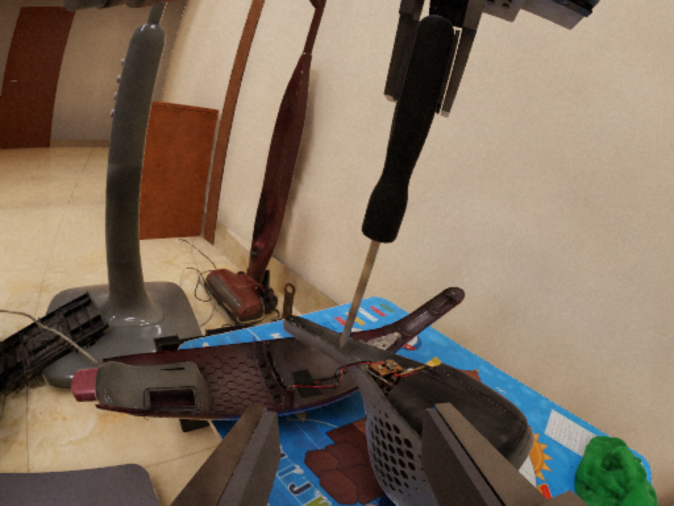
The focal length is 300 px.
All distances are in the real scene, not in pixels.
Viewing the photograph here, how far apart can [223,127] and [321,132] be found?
552 mm

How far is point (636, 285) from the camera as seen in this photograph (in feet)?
1.03

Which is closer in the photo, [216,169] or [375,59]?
[375,59]

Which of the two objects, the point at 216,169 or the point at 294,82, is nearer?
the point at 294,82

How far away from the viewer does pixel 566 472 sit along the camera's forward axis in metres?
0.22

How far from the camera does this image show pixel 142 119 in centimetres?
47.0

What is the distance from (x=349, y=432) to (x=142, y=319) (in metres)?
0.56

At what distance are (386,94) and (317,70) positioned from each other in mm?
822

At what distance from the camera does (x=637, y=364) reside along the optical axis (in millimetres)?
303

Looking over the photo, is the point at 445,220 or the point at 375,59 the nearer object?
the point at 445,220

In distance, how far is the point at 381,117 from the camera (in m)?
0.67

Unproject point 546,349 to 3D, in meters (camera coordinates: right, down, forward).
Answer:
(0.373, 0.172, 0.433)

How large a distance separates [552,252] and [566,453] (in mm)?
320

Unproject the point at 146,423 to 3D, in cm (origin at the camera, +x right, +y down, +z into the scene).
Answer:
(-35.5, 31.8, 43.0)

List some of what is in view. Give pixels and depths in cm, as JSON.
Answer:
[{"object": "black handled screwdriver", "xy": [420, 91], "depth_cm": 11.7}]

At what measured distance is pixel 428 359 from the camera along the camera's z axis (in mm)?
420

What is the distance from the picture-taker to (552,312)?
42.9 cm

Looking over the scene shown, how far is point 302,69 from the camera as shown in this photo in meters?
0.75
